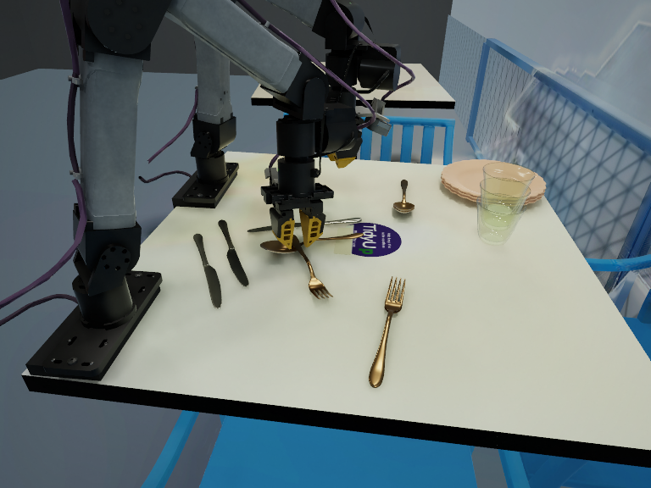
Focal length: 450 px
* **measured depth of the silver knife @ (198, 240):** 81.5 cm
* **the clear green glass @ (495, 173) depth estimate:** 80.7 cm
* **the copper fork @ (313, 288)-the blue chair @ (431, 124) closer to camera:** The copper fork
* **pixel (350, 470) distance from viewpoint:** 77.1 cm
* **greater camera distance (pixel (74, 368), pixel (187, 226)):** Pixel (187, 226)
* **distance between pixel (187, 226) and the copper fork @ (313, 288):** 31.6 cm
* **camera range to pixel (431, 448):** 81.2 cm
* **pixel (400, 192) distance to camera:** 101.2 cm
